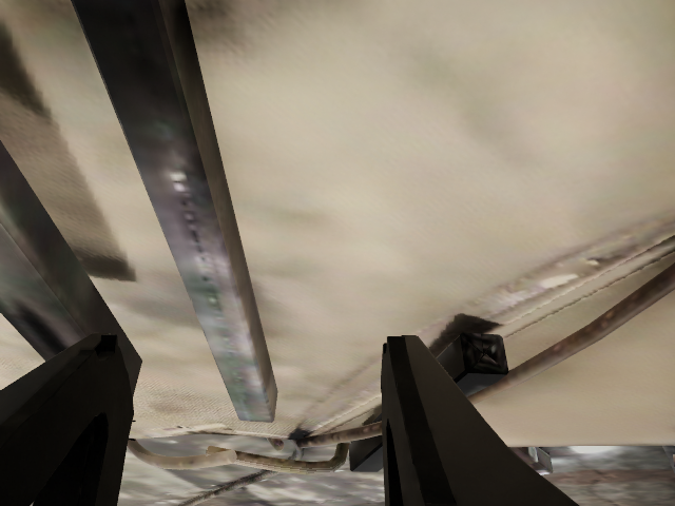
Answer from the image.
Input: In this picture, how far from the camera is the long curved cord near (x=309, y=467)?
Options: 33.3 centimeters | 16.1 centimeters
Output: 33.3 centimeters
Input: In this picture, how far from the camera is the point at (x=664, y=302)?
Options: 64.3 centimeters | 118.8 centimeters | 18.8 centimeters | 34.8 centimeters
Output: 18.8 centimeters
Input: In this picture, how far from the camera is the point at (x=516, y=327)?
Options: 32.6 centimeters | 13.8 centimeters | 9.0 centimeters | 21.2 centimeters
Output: 21.2 centimeters
